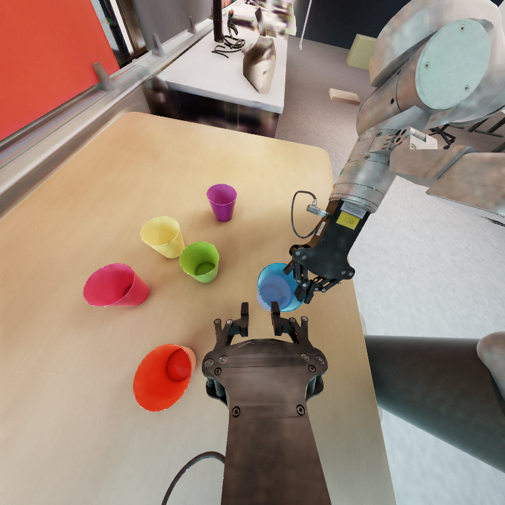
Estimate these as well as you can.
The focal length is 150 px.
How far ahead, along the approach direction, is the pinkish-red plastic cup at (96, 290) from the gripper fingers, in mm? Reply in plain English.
Counting only the direction the gripper points, the pinkish-red plastic cup at (96, 290) is ahead of the jaw tips by 88 millimeters.
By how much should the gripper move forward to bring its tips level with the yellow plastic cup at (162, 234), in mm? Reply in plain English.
Only counting the approach direction, the yellow plastic cup at (162, 234) is forward of the fingertip plane by 217 millimeters.
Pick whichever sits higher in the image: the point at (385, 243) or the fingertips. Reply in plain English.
The point at (385, 243) is higher in the image.
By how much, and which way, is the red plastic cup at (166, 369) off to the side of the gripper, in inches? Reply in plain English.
With respect to the gripper tips, the lateral displacement of the red plastic cup at (166, 369) is 6.4 inches to the left.
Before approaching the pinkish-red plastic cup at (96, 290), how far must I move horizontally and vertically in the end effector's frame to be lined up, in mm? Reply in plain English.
To line the gripper up with the pinkish-red plastic cup at (96, 290) in its own frame, it should move 283 millimeters to the left and 32 millimeters down.
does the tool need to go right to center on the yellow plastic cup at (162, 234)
no
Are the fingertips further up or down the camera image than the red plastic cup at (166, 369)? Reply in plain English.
In the camera image, the fingertips appear further up.
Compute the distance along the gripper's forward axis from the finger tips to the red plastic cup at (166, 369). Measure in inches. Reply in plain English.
The axial distance from the jaws to the red plastic cup at (166, 369) is 1.7 inches.
